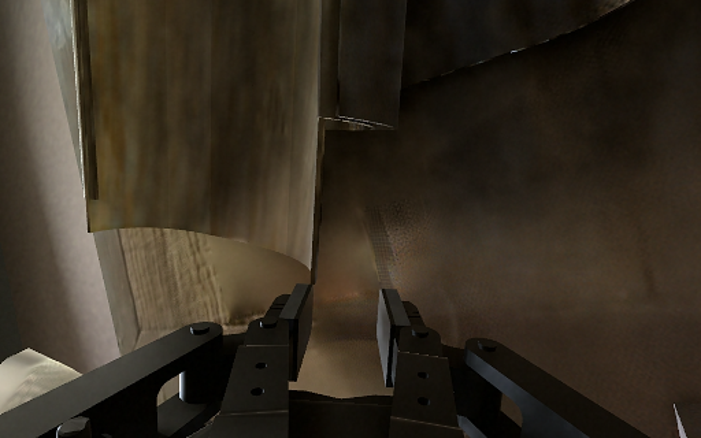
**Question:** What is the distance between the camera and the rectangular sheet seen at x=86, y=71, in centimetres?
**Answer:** 24.5 cm.

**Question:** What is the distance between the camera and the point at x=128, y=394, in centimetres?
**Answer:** 7.8 cm.

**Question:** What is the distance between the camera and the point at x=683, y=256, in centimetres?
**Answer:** 15.5 cm.

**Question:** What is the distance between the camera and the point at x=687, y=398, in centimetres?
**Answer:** 15.9 cm.

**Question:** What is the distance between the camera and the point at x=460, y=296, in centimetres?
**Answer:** 20.7 cm.

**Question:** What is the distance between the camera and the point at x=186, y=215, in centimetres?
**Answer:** 29.2 cm.

